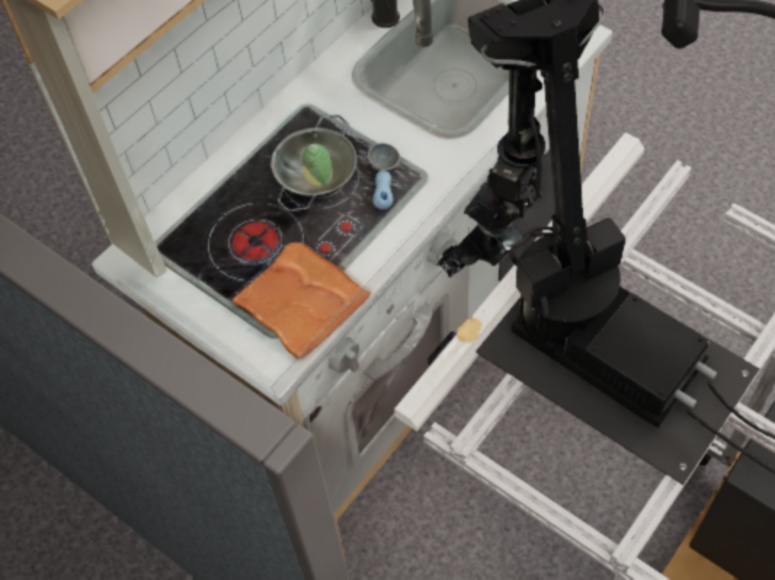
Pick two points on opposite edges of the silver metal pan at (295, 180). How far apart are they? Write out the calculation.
Real size ≈ 9.9 cm
Opposite edges: (279, 184), (348, 139)
Size in pixels = √((348 - 279)² + (184 - 139)²) = 82 px
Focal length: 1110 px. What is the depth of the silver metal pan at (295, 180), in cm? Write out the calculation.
Depth = focal length · real size / size in pixels = 1110 · 9.9 / 82 = 134.0 cm
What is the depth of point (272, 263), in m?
1.23
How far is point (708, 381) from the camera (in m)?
1.17
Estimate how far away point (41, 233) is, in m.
2.04
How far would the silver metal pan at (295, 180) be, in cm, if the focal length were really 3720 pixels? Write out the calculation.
Depth = focal length · real size / size in pixels = 3720 · 9.9 / 82 = 449.1 cm
